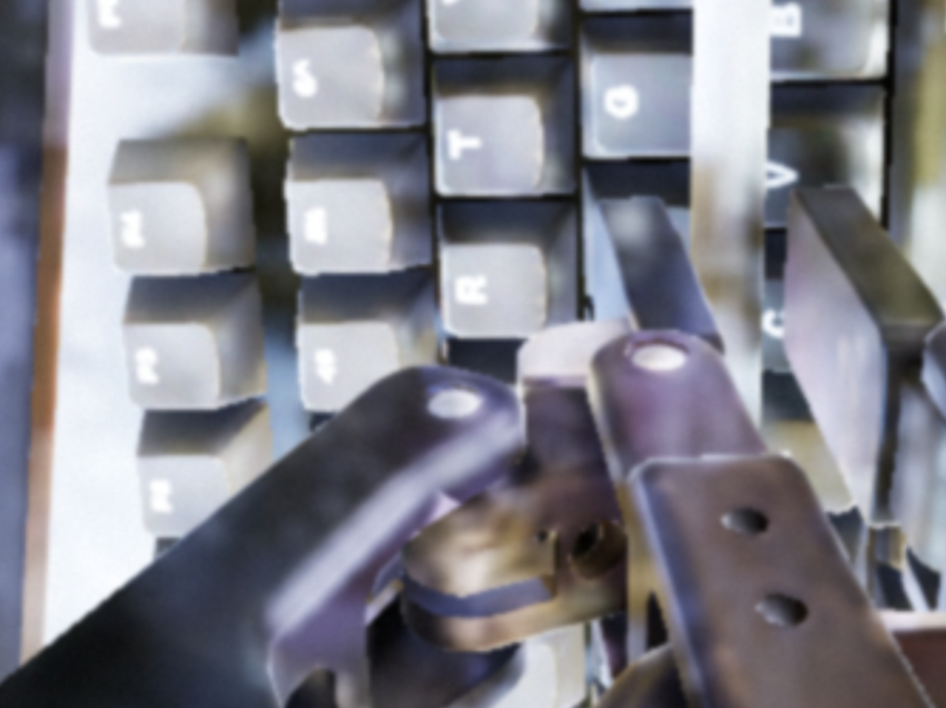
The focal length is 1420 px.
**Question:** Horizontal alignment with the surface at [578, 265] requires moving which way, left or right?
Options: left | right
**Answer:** left

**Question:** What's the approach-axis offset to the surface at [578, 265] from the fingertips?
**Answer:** 17 millimeters

